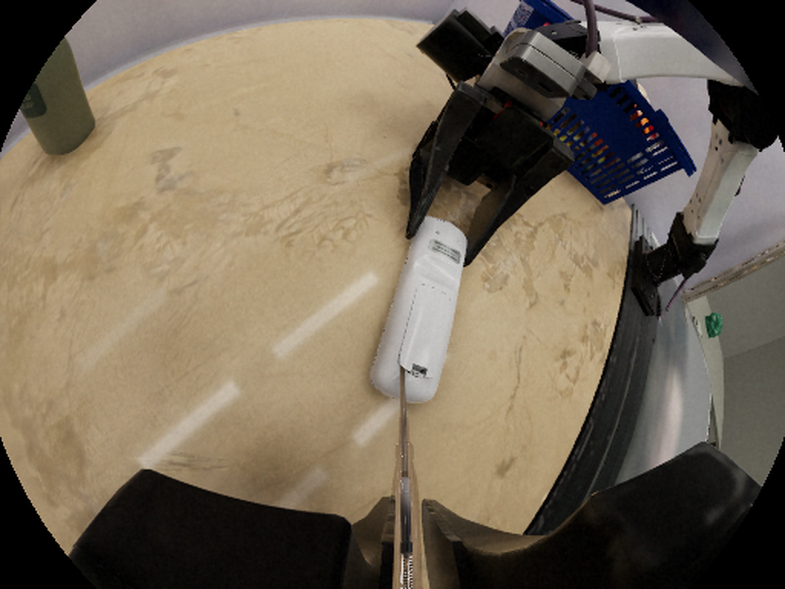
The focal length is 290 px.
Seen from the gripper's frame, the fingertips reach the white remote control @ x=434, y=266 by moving 2.5 cm to the right, 8.0 cm up and 12.5 cm forward.
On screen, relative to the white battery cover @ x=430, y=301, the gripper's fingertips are lower.
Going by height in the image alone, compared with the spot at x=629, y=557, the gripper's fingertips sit higher.
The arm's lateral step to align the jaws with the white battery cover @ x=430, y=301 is 1.9 cm to the right.
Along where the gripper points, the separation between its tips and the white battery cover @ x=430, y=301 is 10.4 cm.
